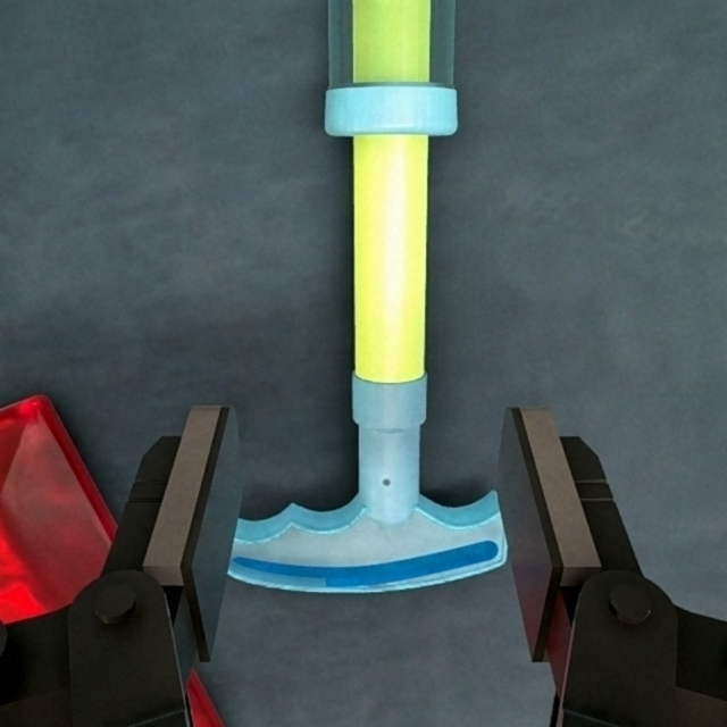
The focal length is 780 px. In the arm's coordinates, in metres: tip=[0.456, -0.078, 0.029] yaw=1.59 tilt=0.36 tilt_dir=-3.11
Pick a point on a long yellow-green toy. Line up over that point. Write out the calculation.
Long yellow-green toy: pixel (384, 102)
Where the gripper would land: (369, 374)
Offset right in the image ≈ 0.004 m
Offset up in the image ≈ 0.063 m
Image right, in the arm's axes = (cos(yaw), sin(yaw)) = (cos(1.59), sin(1.59)) = (-0.019, 1.000)
Image up, in the arm's axes = (-sin(yaw), cos(yaw)) = (-1.000, -0.019)
Move = offset right · image right + offset up · image up = 0.004 · (-0.019, 1.000) + 0.063 · (-1.000, -0.019) = (-0.063, 0.003) m
Goal = tip + move = (0.456, -0.078) + (-0.063, 0.003) = (0.393, -0.075) m
Length of the move = √((-0.063)² + 0.003²) = 0.063 m
Lined up before moving (within 0.02 m)? 0.063 ≥ 0.02, so no
